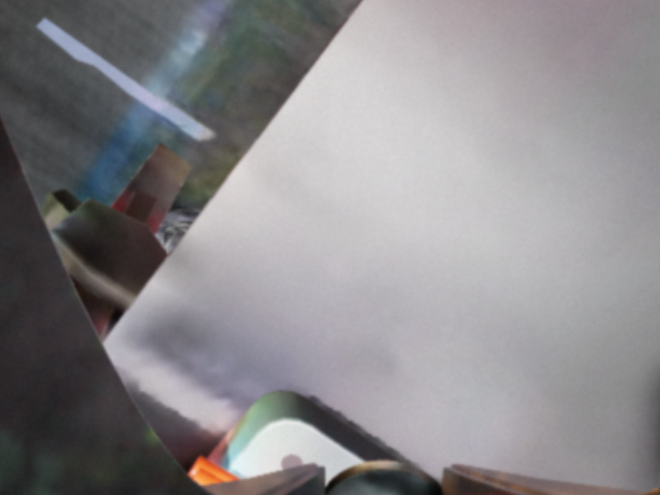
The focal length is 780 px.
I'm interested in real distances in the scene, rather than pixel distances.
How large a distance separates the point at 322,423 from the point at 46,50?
92.9cm

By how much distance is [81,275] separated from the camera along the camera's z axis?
255mm

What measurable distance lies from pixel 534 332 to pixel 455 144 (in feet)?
0.188

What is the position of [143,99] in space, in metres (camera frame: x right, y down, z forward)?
(-0.245, -0.194, 1.034)

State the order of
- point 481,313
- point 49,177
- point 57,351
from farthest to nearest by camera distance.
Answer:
point 49,177 → point 481,313 → point 57,351

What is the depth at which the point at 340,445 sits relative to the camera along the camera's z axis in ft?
0.685

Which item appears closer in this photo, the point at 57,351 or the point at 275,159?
the point at 57,351

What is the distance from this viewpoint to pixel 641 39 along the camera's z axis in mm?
182

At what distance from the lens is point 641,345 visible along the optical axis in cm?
21.1

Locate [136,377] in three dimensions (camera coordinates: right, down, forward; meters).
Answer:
(-0.053, 0.035, 0.216)

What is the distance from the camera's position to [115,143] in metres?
1.056

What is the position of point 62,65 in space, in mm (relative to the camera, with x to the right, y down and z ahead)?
(-345, -235, 1020)

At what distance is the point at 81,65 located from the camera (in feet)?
3.345

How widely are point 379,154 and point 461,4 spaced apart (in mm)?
40

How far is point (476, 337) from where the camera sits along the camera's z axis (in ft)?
0.692

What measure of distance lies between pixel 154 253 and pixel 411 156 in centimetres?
12.6

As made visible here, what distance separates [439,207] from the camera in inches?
7.78

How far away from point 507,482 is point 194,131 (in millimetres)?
1009

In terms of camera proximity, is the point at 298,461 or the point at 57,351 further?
the point at 298,461

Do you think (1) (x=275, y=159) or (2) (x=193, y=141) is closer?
(1) (x=275, y=159)

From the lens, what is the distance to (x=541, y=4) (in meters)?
0.179

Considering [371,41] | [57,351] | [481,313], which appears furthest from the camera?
[481,313]

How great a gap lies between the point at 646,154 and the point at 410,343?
78 millimetres
